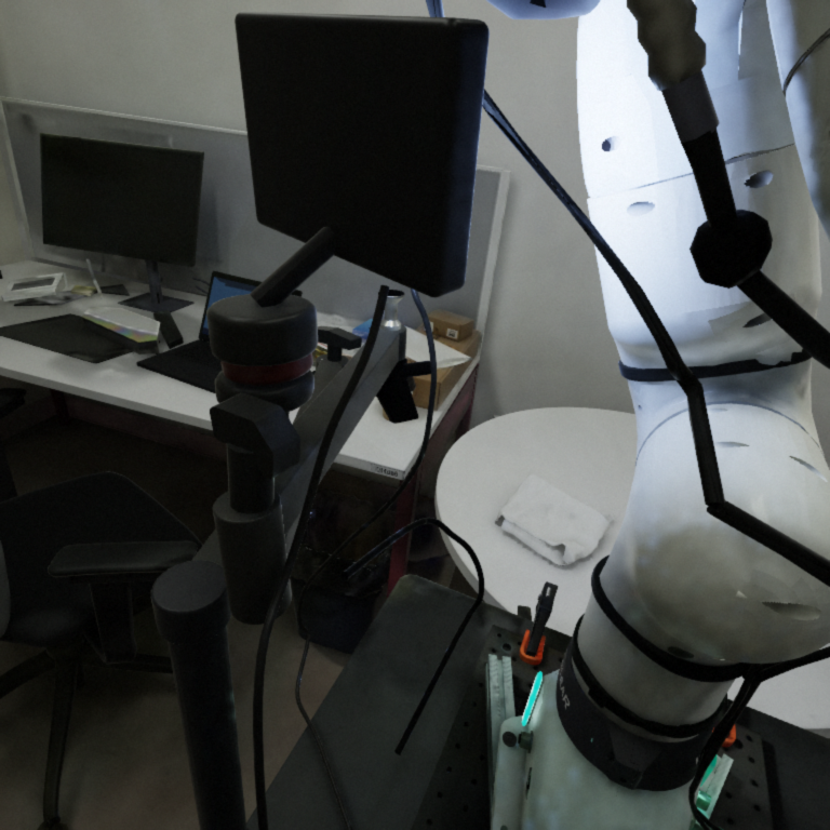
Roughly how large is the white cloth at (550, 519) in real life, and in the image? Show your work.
True size ≈ 17.7 cm
Edges: (511, 496), (596, 546)
Apparent size = √((596 − 511)² + (546 − 496)²) = 99 px
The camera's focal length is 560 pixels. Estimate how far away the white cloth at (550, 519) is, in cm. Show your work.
Distance = focal length × true size / apparent size = 560 × 17.7 / 99 = 100.1 cm
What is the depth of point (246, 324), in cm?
23.3
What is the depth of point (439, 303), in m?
1.789
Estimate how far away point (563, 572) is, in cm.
96.4
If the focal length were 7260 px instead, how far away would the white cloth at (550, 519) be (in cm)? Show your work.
Distance = focal length × true size / apparent size = 7260 × 17.7 / 99 = 1298.0 cm
